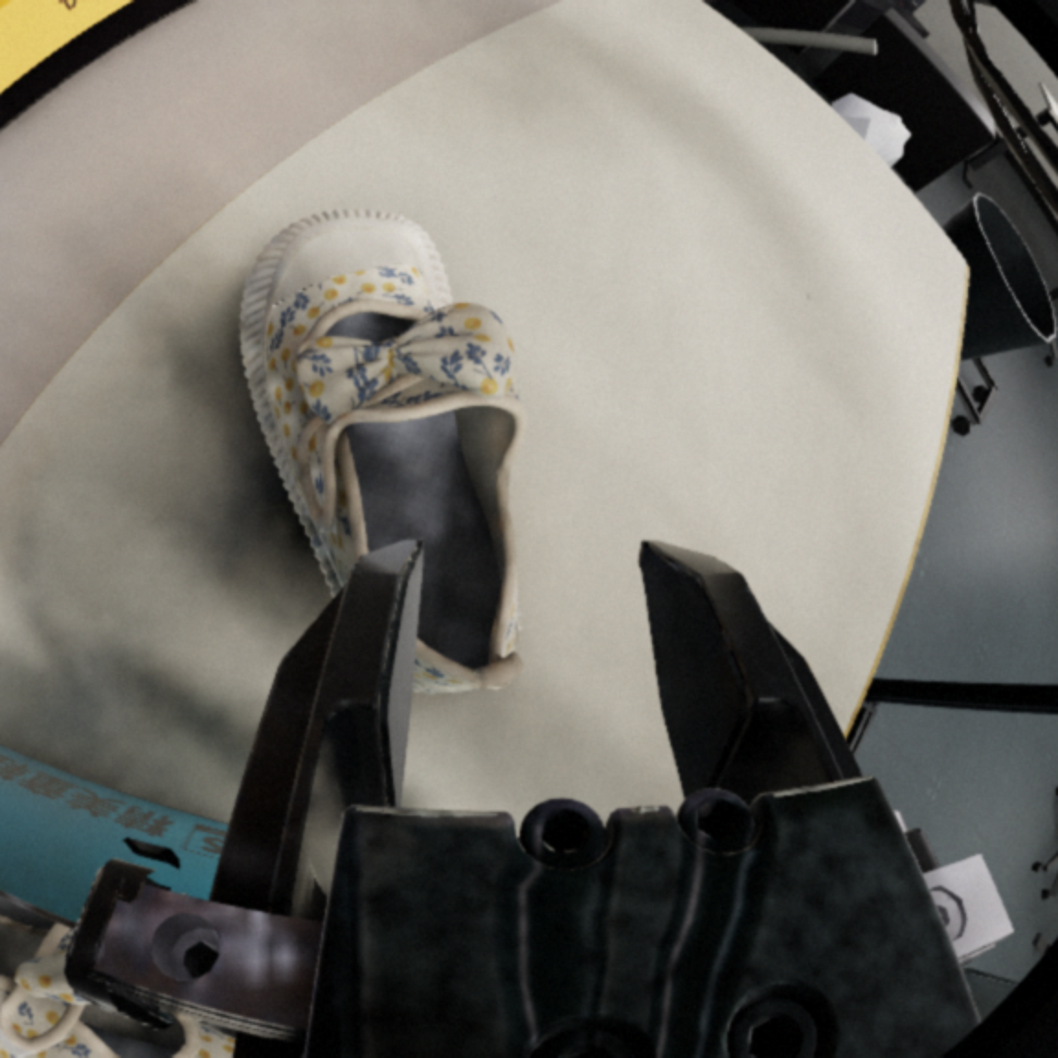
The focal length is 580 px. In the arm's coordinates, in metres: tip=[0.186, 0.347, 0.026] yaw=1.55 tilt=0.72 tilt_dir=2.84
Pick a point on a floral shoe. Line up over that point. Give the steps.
Floral shoe: at (412, 412)
Where the gripper would land: (443, 578)
Gap right in the image: about -0.022 m
Gap up in the image: about 0.037 m
Image right, in the arm's axes = (cos(yaw), sin(yaw)) = (cos(1.55), sin(1.55)) = (0.021, 1.000)
Image up, in the arm's axes = (-sin(yaw), cos(yaw)) = (-1.000, 0.021)
Move = gap right * image right + gap up * image up = -0.022 * (0.021, 1.000) + 0.037 * (-1.000, 0.021) = (-0.037, -0.021) m
New position = tip + move = (0.186, 0.347) + (-0.037, -0.021) = (0.149, 0.326) m
Distance to move = sqrt((-0.037)^2 + (-0.021)^2) = 0.043 m
Lined up before moving (within 0.02 m)? 0.043 >= 0.02, so no
